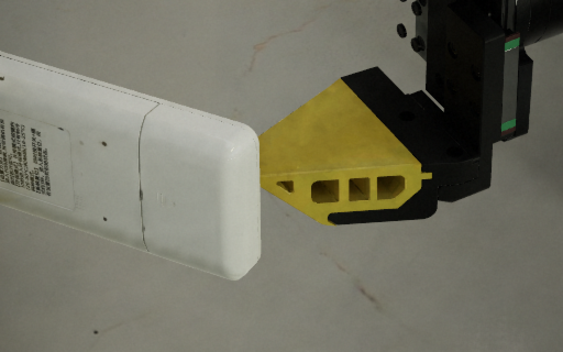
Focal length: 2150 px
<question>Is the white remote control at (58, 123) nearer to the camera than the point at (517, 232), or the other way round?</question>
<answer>The white remote control at (58, 123).</answer>
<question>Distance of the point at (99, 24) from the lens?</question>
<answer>95.6 cm.</answer>
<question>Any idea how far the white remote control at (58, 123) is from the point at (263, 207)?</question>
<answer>19.9 cm.</answer>
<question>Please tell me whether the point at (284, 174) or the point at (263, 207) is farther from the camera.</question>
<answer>The point at (263, 207).</answer>
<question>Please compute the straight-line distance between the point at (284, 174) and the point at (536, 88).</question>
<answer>22.2 cm.</answer>
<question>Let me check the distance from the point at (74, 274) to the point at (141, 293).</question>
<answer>2.8 cm.</answer>
